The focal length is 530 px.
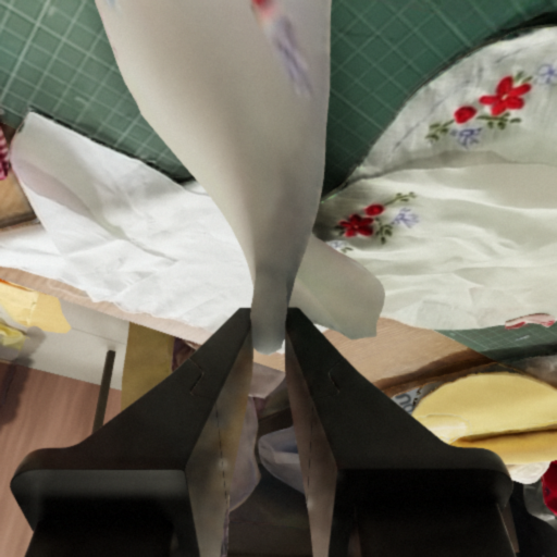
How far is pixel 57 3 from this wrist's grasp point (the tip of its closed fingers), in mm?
144

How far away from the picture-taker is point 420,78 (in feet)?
0.728

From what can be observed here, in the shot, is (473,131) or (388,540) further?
(473,131)

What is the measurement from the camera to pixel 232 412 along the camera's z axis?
120mm

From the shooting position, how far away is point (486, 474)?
3.26 inches

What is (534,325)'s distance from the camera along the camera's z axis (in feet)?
1.371

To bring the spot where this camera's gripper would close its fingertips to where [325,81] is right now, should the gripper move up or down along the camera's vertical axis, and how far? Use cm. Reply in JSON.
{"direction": "up", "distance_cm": 4.6}

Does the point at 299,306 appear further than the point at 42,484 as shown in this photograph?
Yes

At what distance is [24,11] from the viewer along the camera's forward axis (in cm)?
19.7

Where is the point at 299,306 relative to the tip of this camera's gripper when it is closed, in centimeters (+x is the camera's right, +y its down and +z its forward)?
(1.0, -0.1, 4.0)

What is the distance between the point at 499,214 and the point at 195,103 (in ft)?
0.635

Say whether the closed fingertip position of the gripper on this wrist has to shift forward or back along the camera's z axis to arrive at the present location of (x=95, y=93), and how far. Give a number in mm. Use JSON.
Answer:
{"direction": "forward", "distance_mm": 73}

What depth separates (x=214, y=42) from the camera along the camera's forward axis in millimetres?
124

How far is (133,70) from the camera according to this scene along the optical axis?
0.196 m

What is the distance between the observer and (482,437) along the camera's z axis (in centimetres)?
52.0

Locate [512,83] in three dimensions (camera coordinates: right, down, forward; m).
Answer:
(0.098, -0.082, 0.221)

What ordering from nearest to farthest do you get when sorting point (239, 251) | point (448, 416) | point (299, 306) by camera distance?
1. point (299, 306)
2. point (239, 251)
3. point (448, 416)

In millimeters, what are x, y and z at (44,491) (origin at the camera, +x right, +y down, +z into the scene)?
(-38, 35, 85)

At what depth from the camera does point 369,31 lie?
203 mm

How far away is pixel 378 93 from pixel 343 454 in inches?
7.20

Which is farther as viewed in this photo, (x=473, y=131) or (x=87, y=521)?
(x=473, y=131)

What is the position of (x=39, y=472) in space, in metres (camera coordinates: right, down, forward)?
(-0.037, 0.030, 0.082)

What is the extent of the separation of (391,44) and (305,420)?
0.524 ft

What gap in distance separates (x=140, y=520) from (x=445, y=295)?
0.311m

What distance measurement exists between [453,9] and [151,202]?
0.168 m

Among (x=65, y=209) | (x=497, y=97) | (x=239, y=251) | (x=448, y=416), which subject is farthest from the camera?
(x=448, y=416)

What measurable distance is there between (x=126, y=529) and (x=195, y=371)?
0.109ft
